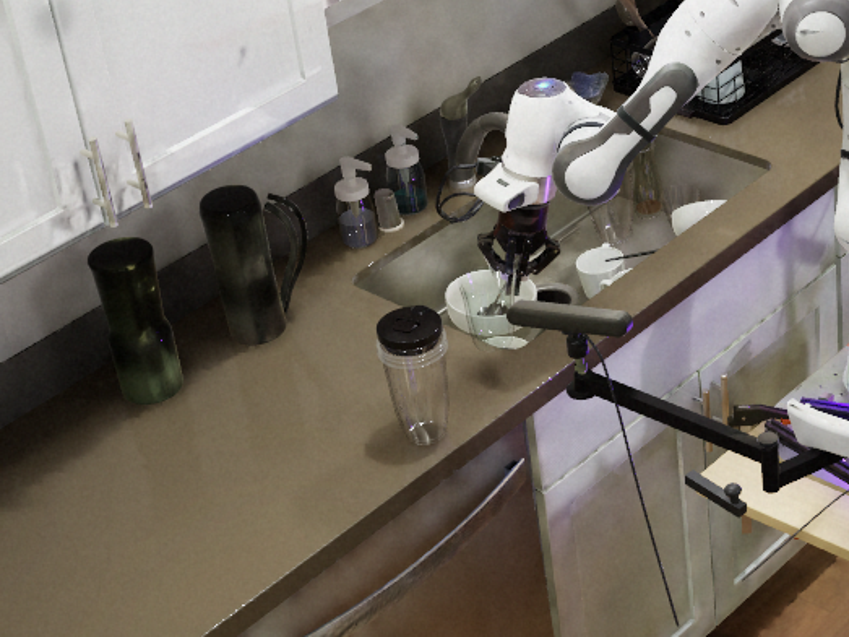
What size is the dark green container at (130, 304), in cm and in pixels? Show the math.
Real size ≈ 27.0 cm
Opposite edges: (115, 238), (158, 402)
Size in the image = √((158 - 115)² + (402 - 238)²) = 170 px
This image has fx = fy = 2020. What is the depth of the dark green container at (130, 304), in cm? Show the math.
Distance = focal length × real size / size in the image = 2020 × 27.0 / 170 = 320.8 cm
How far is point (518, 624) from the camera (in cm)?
330.3
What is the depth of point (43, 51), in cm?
261.5
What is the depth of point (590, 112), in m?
2.94
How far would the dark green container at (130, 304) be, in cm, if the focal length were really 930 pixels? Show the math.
Distance = focal length × real size / size in the image = 930 × 27.0 / 170 = 147.7 cm
